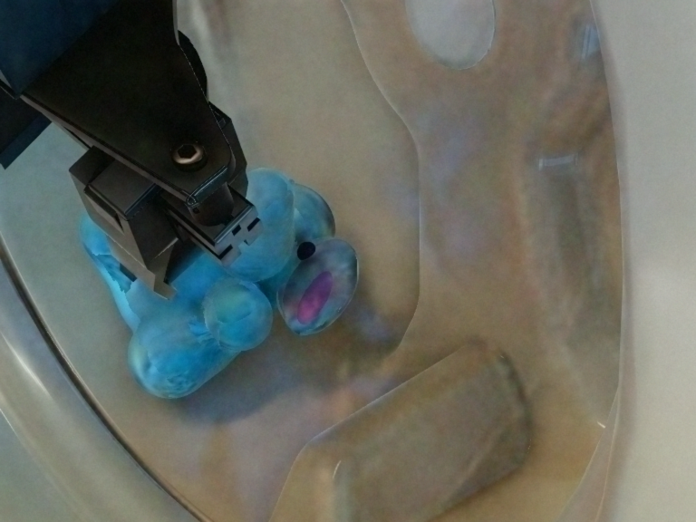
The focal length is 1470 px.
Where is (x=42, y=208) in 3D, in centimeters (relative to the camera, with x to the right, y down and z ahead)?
(-8.3, -1.4, 39.9)

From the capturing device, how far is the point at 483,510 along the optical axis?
342 mm

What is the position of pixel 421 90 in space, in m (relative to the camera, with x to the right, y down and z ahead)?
(0.018, -0.041, 0.357)

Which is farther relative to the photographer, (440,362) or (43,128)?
(440,362)

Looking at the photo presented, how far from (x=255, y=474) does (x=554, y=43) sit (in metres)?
0.131

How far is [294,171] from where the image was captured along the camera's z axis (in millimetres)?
429

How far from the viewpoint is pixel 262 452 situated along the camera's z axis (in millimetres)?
377

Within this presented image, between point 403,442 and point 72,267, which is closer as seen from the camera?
point 403,442

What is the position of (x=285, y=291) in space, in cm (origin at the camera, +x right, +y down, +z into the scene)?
(-1.6, 0.8, 37.7)

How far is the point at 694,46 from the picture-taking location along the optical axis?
158 millimetres

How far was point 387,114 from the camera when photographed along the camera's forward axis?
39.3 cm

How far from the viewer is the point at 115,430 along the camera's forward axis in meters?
0.375

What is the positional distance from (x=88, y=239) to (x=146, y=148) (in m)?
0.133

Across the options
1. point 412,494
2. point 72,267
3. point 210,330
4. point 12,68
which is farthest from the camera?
point 72,267

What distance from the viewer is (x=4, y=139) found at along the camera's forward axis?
0.310 meters

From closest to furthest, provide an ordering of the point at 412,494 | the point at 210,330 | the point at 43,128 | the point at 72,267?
the point at 43,128
the point at 412,494
the point at 210,330
the point at 72,267

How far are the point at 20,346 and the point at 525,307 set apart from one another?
13.0cm

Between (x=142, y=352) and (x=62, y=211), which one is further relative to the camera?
(x=62, y=211)

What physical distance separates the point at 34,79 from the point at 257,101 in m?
0.186

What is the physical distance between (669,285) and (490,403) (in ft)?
0.624

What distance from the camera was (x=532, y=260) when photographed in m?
0.347

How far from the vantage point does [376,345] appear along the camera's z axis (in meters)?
0.414

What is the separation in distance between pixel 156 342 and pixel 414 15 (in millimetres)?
101
